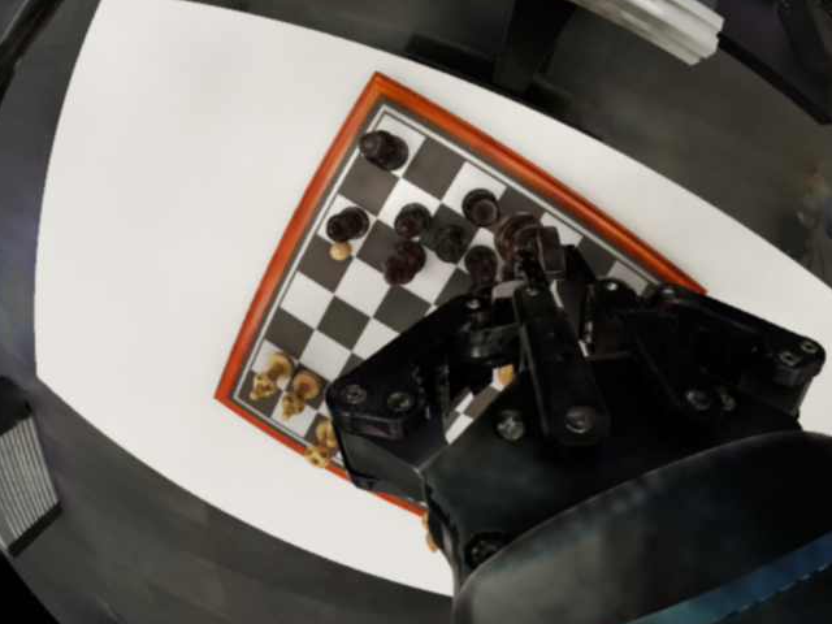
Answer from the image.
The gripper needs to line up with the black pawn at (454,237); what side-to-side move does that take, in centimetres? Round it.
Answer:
Close to 4 cm to the left.
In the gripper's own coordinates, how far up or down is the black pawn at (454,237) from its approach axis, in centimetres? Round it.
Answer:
You'd move 3 cm down.
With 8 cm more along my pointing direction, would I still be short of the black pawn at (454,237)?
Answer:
Yes.
